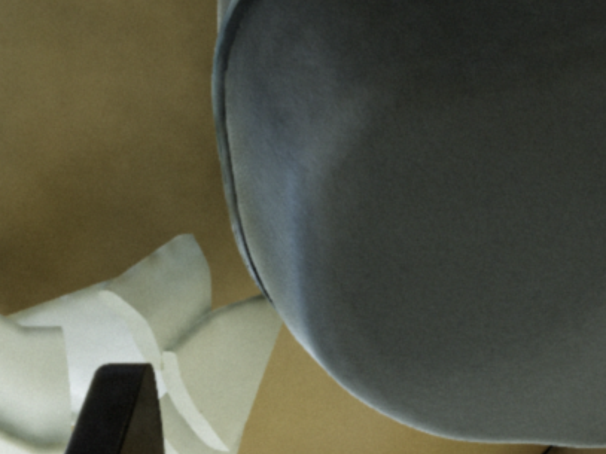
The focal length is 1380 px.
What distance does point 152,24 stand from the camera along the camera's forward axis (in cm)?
43.2

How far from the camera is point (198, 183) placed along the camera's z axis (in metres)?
0.472

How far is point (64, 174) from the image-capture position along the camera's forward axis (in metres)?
0.464

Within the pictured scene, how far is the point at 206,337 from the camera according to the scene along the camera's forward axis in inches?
15.39

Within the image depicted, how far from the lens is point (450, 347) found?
1.263 ft

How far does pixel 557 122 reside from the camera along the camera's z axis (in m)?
0.325

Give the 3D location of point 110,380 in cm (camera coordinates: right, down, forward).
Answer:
(-2.4, 1.9, 17.8)

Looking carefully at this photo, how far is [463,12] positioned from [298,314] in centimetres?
9.9

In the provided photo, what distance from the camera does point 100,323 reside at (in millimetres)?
420

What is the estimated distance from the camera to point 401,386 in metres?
0.396

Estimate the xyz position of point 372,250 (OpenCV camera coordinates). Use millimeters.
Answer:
(17, 6, 343)

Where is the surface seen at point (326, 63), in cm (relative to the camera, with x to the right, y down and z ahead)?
(0.5, -3.7, 31.3)

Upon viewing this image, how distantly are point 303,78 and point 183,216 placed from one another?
0.562 feet

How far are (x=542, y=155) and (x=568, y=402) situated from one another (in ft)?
0.410

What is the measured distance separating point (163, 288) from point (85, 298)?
0.052m

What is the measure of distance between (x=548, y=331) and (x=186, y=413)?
0.348 ft

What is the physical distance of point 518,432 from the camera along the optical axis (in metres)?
0.440

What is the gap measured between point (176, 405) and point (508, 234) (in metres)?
0.111
